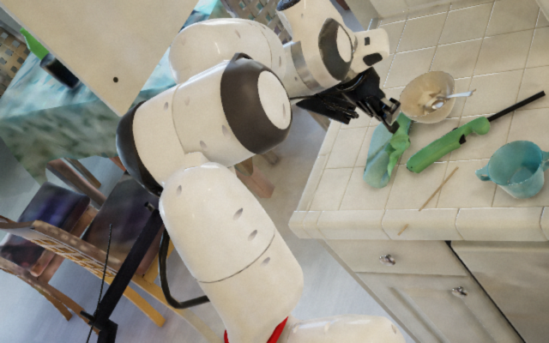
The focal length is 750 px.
sensor-to-bowl near (433, 87) distance (feet):
5
the blue cup near (528, 163) compared to the surface at (246, 28), nearer:
surface at (246, 28)
Euclidean the surface at (137, 228)–the spoon near (437, 104) (feet):
5
